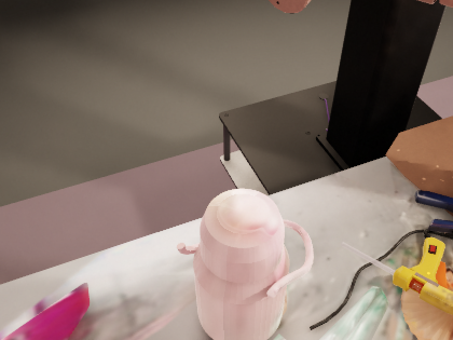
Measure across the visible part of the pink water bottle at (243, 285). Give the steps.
True size ≈ 13.6 cm
Opposite edges: (196, 297), (308, 271)
Apparent size = sqrt((308 - 196)^2 + (297 - 271)^2) = 115 px
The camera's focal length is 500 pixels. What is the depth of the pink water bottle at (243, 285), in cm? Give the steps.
Depth = focal length * true size / apparent size = 500 * 13.6 / 115 = 59.1 cm
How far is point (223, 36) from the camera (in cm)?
228.7
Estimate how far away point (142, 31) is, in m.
2.298
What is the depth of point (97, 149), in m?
1.749
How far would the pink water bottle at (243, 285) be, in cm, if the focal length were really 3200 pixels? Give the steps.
Depth = focal length * true size / apparent size = 3200 * 13.6 / 115 = 378.4 cm
